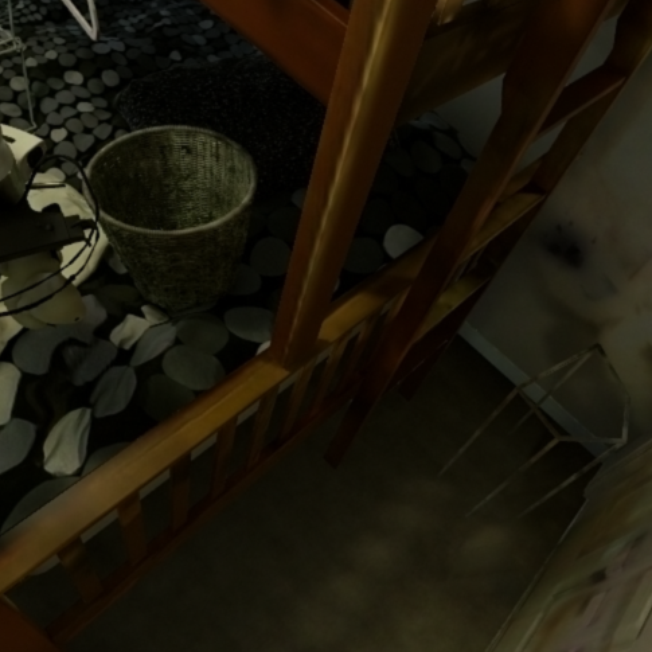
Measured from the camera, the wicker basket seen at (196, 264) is 1.06 m away.
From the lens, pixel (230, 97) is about 1.41 m away.
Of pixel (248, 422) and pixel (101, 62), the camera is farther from pixel (248, 422).
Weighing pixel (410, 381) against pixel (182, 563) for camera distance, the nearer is pixel (182, 563).
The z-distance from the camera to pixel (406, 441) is 2.03 m.
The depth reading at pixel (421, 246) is 1.26 m.
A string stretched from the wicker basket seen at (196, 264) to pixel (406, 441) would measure 1.20 m.
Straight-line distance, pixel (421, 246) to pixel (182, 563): 1.10 m.
